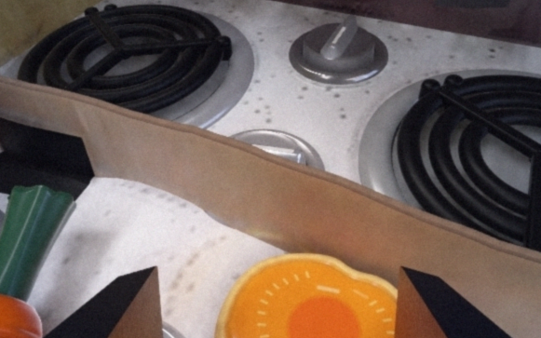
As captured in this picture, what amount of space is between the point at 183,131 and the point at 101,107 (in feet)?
0.11

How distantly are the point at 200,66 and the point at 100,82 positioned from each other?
50 mm

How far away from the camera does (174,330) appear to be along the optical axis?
0.439ft

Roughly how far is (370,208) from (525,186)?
89mm

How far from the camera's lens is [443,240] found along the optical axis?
0.359ft

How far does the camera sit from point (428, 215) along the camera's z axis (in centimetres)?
10.7

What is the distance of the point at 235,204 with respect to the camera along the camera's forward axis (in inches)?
5.91

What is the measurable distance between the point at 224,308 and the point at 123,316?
2.07 inches

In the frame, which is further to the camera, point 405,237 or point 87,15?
point 87,15

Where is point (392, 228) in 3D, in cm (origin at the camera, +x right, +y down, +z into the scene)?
(3.4, 1.7, 11.7)

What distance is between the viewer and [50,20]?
0.27 meters

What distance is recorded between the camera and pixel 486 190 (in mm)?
154

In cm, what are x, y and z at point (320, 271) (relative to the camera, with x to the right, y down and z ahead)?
(1.6, 3.2, 13.2)

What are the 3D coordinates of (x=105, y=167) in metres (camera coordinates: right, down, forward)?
(-0.068, -0.001, 0.177)

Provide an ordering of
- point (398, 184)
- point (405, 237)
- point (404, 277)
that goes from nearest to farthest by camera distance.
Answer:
1. point (404, 277)
2. point (405, 237)
3. point (398, 184)

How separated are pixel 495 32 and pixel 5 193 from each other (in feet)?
0.85

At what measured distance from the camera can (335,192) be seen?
0.12m

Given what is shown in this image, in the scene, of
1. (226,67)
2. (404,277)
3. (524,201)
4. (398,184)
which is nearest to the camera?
(404,277)

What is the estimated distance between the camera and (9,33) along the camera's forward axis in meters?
0.25

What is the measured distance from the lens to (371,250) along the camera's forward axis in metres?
0.13

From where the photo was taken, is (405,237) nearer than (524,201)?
Yes

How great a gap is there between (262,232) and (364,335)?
0.05m

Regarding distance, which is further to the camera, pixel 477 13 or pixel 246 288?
pixel 477 13
